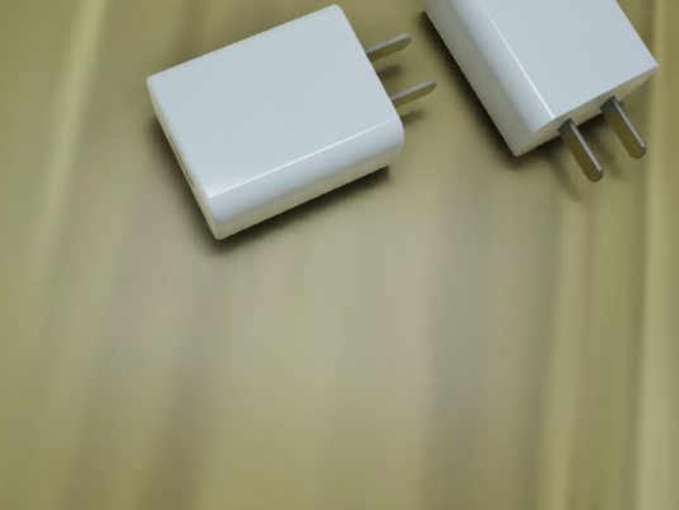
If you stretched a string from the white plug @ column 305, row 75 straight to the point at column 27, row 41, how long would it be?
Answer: 71 mm.
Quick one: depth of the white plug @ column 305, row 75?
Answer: 174 mm.
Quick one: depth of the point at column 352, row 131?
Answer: 172 mm.
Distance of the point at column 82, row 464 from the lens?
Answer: 173 mm.
